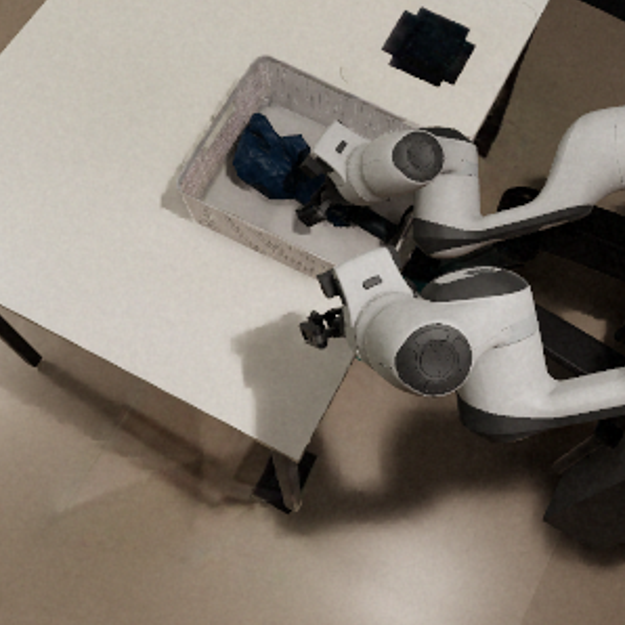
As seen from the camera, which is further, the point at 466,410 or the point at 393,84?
the point at 393,84

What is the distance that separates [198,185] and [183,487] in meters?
0.883

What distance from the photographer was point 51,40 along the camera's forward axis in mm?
1573

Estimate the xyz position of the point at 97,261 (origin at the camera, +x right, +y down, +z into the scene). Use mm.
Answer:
(-341, -84, 1430)

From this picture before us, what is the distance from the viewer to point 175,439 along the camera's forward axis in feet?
6.887

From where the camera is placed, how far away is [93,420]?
2.117 metres

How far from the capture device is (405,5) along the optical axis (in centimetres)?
159.8

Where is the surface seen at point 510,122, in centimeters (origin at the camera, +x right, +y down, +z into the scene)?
(55.7, -53.4, 238.0)

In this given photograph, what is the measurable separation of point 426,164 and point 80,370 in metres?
1.282

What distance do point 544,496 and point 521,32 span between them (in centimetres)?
107.6

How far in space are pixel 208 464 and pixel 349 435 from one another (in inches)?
13.12

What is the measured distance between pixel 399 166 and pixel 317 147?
0.523 feet

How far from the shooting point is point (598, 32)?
8.145 feet

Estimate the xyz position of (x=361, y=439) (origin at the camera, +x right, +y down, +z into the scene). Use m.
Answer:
(0.120, 0.301, 2.091)

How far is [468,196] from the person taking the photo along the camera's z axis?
1203mm

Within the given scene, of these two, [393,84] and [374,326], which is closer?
[374,326]

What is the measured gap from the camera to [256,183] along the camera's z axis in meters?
1.419

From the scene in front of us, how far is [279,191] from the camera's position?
4.647 feet

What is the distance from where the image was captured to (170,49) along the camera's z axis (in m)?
1.566

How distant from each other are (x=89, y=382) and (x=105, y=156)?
80.3cm
